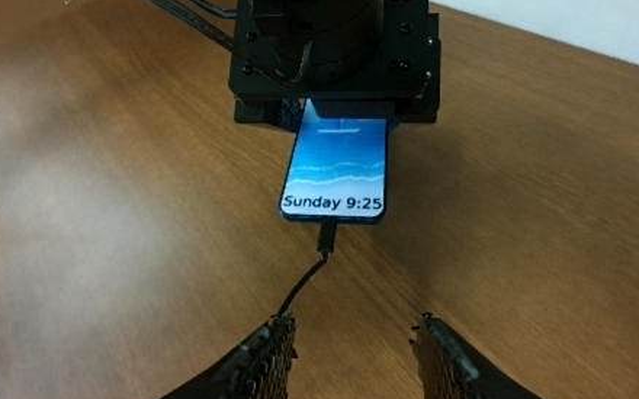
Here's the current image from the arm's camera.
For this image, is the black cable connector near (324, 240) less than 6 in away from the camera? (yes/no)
No.
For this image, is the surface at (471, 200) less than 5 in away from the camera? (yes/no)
No.
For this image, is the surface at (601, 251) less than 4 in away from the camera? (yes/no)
No.
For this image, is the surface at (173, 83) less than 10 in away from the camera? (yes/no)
No.
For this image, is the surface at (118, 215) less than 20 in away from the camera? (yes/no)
Yes.
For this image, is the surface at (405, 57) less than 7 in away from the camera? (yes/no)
Yes.
